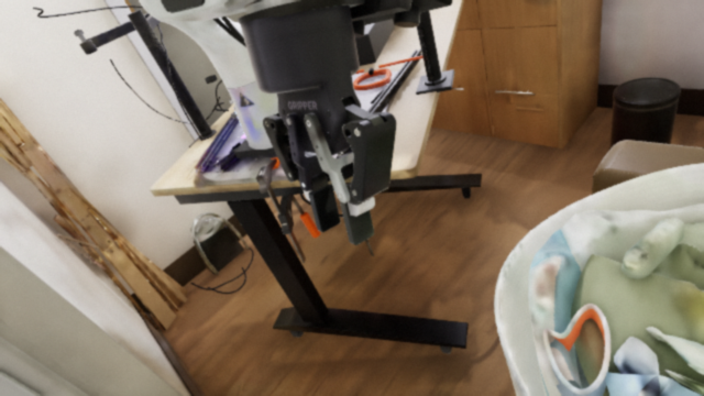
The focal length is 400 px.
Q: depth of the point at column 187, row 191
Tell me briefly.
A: About 95 centimeters.
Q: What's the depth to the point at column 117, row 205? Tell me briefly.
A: 164 centimeters, roughly.
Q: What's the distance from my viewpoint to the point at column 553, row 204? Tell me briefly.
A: 158 centimeters.
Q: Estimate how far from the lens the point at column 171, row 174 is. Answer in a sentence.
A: The point at column 171, row 174 sits about 102 centimeters away.
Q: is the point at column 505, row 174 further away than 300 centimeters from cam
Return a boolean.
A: False
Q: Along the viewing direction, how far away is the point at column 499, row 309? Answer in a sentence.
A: The camera is 41 centimeters from the point at column 499, row 309.
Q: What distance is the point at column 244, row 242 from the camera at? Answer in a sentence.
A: That's 196 centimeters.
